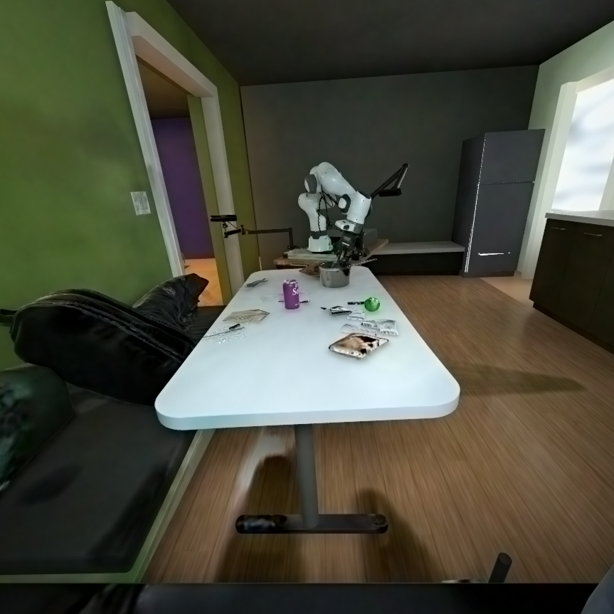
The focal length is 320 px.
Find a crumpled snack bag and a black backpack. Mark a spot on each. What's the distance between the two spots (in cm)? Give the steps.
Crumpled snack bag: at (361, 347), depth: about 96.7 cm
Black backpack: at (108, 339), depth: about 101.5 cm
Difference in the image plane: about 79.3 cm
Depth difference = 101.5 - 96.7 = 4.8 cm
Distance = sqrt(difference in the image plane^2 + depth difference^2) = sqrt(79.3^2 + 4.8^2) = 79.4 cm
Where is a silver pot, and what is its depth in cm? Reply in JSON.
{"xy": [337, 279], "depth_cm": 163.3}
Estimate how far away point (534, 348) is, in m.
2.497
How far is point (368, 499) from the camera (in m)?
1.355
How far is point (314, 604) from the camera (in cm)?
57.9
